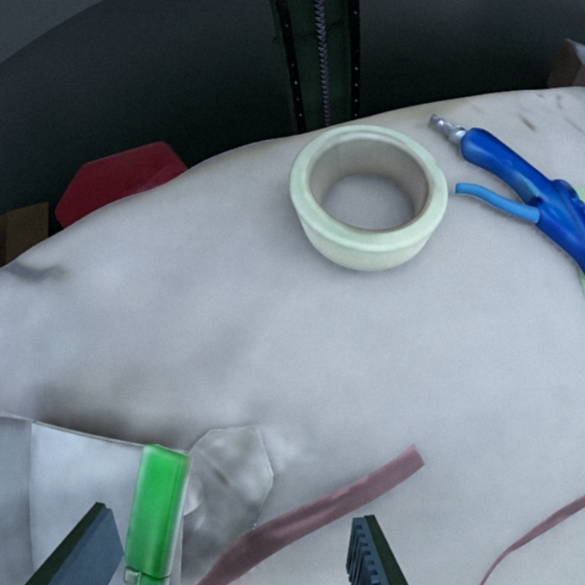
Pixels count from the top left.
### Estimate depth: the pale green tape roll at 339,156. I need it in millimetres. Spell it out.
Two hundred fifty-three millimetres

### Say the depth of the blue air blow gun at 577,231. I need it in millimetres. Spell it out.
Two hundred twenty-eight millimetres

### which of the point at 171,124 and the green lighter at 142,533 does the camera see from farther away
The point at 171,124

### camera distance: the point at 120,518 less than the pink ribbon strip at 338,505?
Yep

